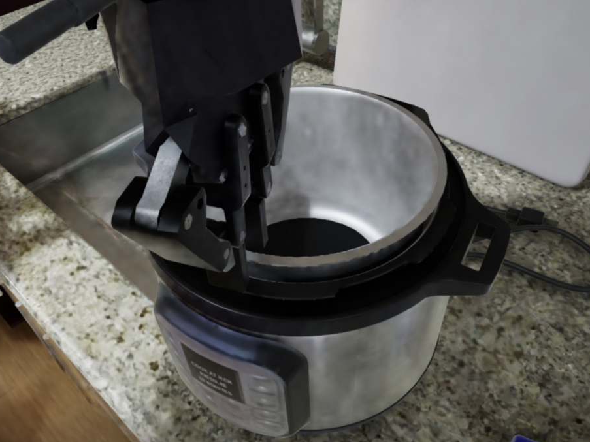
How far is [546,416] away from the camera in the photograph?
0.43m

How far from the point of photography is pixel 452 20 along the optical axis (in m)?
0.62

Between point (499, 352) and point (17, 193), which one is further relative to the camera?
point (17, 193)

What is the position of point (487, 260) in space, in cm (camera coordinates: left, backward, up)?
(-11.7, -31.2, -2.4)

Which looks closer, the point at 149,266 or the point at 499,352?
the point at 499,352

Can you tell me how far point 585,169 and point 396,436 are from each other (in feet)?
1.28

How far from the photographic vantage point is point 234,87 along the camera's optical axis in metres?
0.17

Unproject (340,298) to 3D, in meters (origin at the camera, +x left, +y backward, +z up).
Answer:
(-0.026, -0.297, -0.045)

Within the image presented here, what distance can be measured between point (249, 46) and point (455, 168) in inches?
9.81

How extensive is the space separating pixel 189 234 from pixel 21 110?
0.80 meters

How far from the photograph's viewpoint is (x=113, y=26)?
16.1 centimetres

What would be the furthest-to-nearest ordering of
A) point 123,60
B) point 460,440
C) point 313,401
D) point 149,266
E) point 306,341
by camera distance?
1. point 149,266
2. point 460,440
3. point 313,401
4. point 306,341
5. point 123,60

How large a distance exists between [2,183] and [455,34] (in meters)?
0.63

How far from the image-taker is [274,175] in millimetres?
468

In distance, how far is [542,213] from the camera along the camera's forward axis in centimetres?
57.3

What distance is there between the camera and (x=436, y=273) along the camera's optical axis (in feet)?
1.00

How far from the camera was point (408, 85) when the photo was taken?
70.6cm
